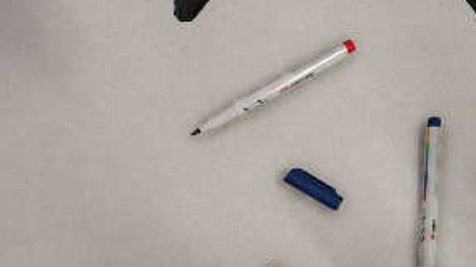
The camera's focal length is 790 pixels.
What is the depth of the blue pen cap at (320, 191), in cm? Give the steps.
Actual size: about 4.1 cm
Opposite edges: (288, 173), (341, 203)
Apparent size = sqrt((341 - 288)^2 + (203 - 173)^2) = 61 px
Depth = focal length * actual size / apparent size = 790 * 4.1 / 61 = 53.1 cm
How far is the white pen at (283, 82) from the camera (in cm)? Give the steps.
Actual size: about 13.5 cm
Opposite edges: (191, 135), (353, 43)
Apparent size = sqrt((353 - 191)^2 + (135 - 43)^2) = 186 px
Depth = focal length * actual size / apparent size = 790 * 13.5 / 186 = 57.3 cm
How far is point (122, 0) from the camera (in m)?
0.563
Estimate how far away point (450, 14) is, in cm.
58.7
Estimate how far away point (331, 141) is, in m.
0.552
